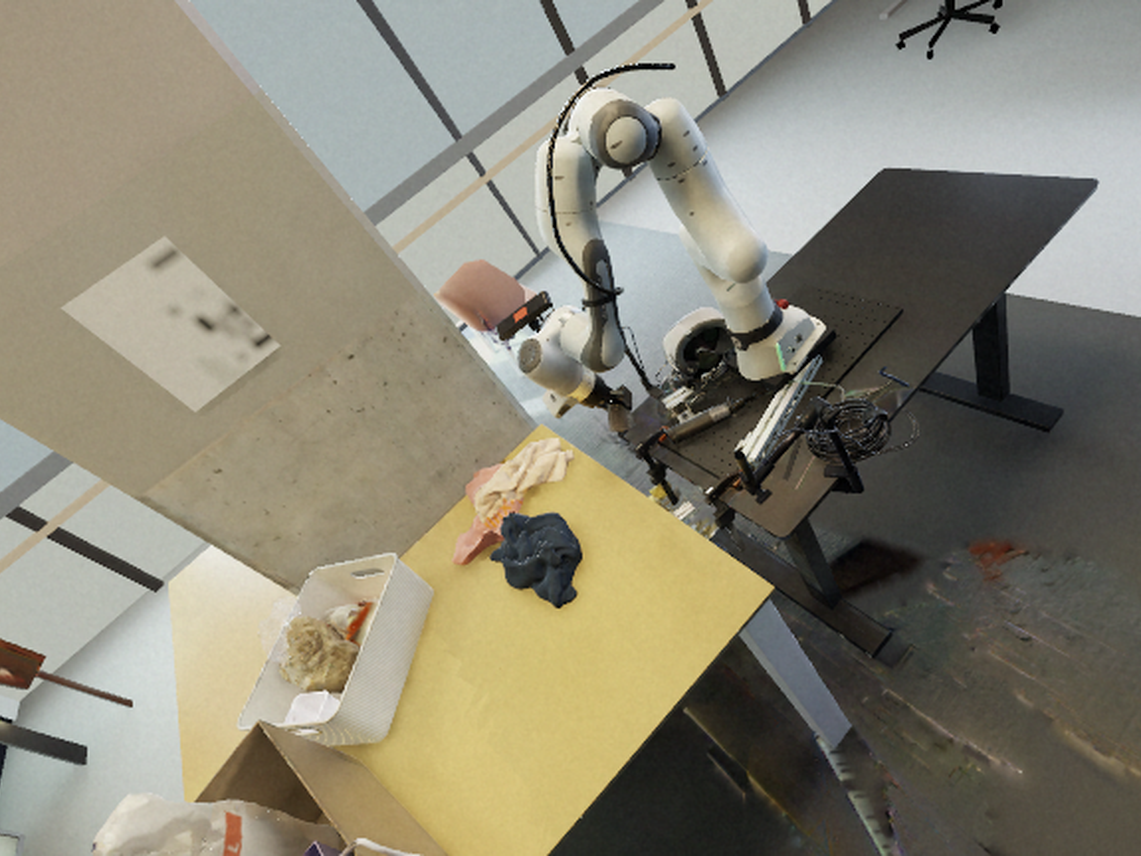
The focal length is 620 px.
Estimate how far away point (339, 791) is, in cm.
106.0
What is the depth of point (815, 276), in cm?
172.0
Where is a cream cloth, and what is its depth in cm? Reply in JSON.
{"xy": [543, 454], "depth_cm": 165.8}
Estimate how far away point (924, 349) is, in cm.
138.3
